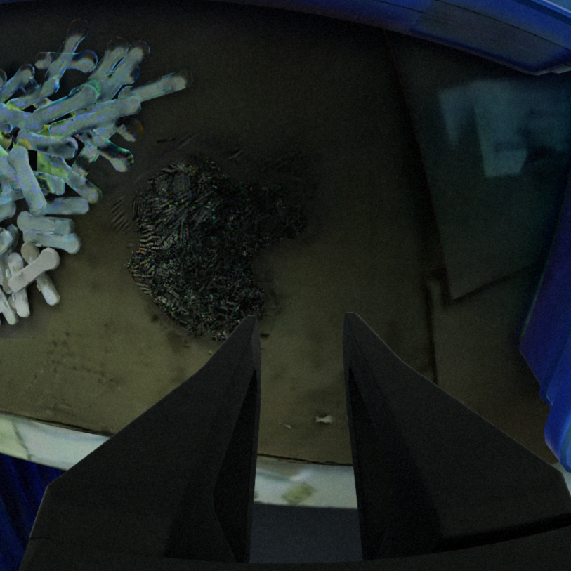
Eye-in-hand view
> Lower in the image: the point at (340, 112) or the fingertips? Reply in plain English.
The fingertips are lower in the image.
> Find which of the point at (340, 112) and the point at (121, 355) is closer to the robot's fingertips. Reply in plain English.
If you compare the point at (340, 112) and the point at (121, 355), the one nearest the gripper jaws is the point at (340, 112).
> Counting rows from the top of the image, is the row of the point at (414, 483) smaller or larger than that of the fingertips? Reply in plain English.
The row number is larger for the point at (414, 483).
